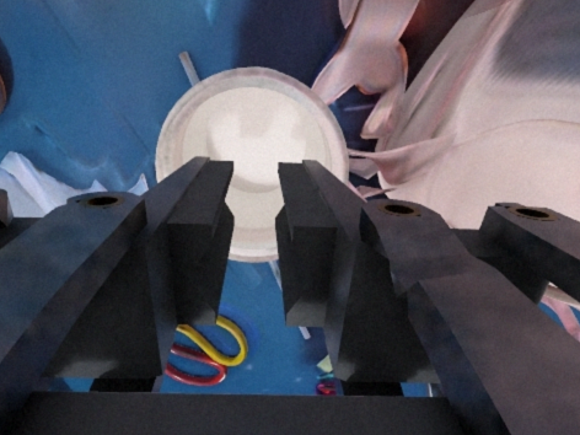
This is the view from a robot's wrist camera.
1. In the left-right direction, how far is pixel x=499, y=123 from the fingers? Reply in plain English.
From here, 115 mm right.
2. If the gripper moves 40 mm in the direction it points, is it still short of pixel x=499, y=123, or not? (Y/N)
Y.
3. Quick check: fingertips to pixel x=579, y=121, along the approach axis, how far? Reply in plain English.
34 mm ahead.
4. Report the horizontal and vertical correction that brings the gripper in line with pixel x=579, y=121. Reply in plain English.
124 mm right and 19 mm up.
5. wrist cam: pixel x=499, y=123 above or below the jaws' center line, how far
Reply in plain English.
16 mm up in the tool frame.
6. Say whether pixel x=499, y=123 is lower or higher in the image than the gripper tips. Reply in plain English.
In the image, pixel x=499, y=123 appears higher than the gripper tips.
